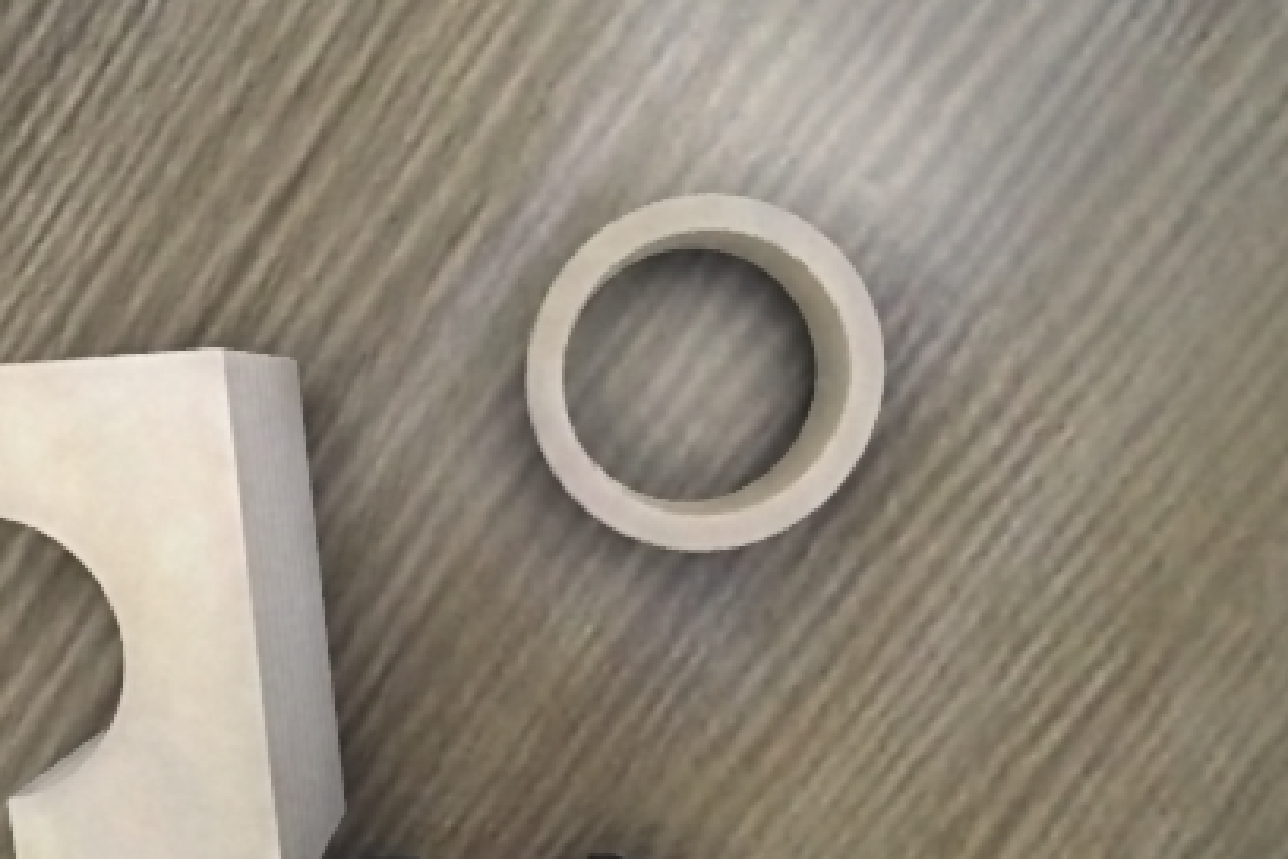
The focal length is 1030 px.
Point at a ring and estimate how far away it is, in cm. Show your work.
Position in the image: (828, 459)
Edge pixels: (705, 192), (705, 549)
Size in the image = 549 - 192 = 357 px
Actual size ≈ 4.1 cm
Depth = focal length · actual size / size in the image = 1030 · 4.1 / 357 = 11.8 cm
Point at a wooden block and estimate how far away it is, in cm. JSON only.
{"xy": [235, 595], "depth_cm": 10.7}
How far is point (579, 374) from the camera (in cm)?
13.4
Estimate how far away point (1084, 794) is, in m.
0.139
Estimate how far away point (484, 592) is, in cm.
13.7
